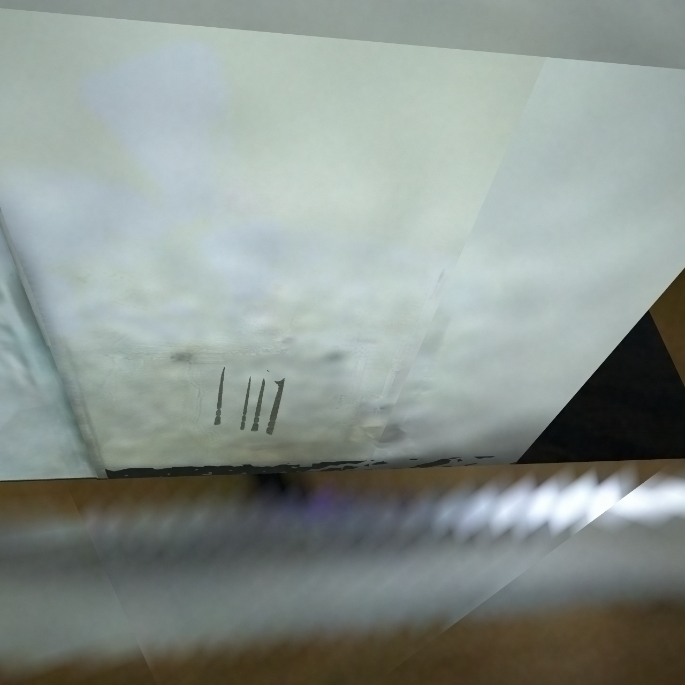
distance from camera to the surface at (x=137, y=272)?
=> About 2.08 m.
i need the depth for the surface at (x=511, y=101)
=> About 1.69 m.
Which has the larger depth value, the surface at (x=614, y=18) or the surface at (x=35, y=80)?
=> The surface at (x=614, y=18).
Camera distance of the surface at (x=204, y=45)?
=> About 1.48 m.
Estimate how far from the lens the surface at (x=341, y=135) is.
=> About 1.72 m.
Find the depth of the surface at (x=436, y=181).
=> About 1.89 m.
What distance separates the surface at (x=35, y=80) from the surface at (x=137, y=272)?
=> About 0.69 m.
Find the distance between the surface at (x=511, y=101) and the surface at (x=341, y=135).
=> About 0.45 m.
